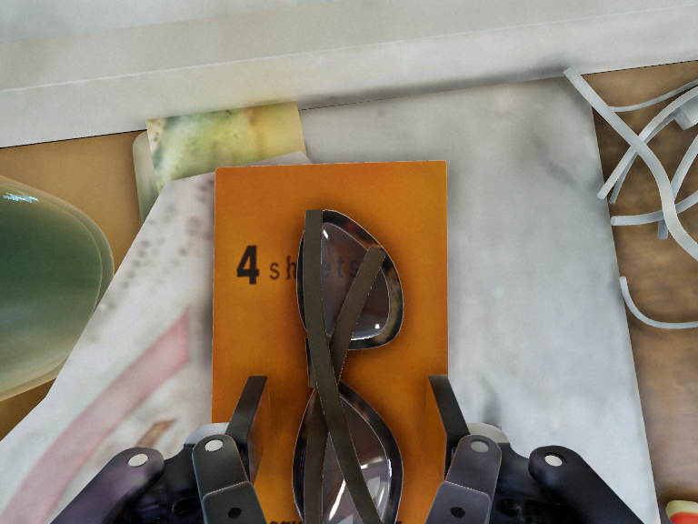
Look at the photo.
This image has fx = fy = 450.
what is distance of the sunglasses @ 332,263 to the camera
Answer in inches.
7.1 in.
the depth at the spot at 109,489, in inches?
4.3 in.
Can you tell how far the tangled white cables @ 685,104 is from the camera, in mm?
215 mm.
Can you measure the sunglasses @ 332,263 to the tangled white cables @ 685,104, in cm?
18.6 cm.
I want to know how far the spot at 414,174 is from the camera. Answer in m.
0.188 m.
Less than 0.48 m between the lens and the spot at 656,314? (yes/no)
Yes.
